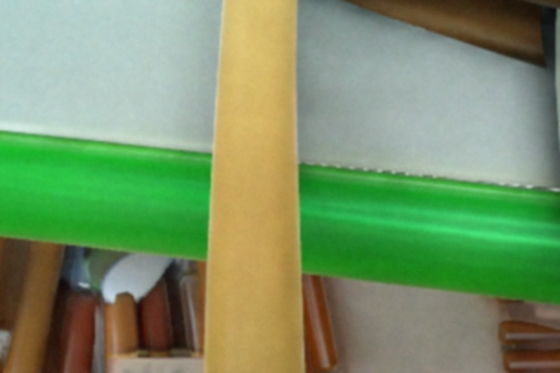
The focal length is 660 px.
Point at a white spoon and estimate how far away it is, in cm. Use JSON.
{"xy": [131, 269], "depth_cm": 45.8}
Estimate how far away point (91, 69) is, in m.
0.170
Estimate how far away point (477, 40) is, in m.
0.165
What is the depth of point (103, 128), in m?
0.164
